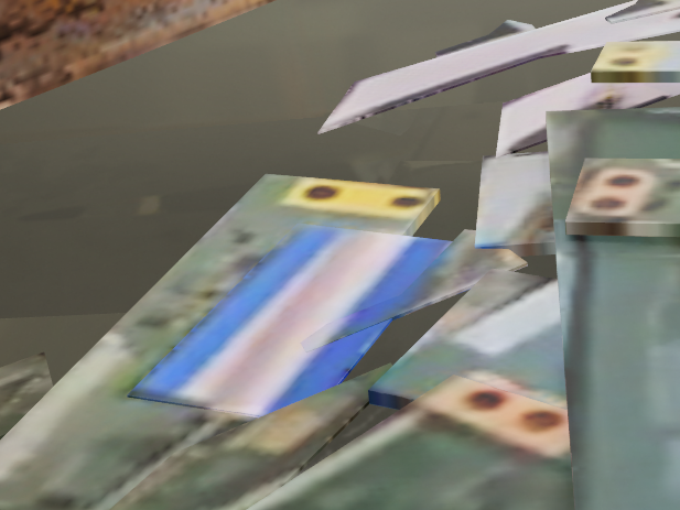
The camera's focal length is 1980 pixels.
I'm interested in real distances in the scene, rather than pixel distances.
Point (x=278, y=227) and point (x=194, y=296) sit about one inch from each other.
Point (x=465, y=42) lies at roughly fourteen inches from the camera.
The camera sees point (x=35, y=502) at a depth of nine inches.
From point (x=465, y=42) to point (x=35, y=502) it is six inches.
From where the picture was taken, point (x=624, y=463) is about eight inches away.
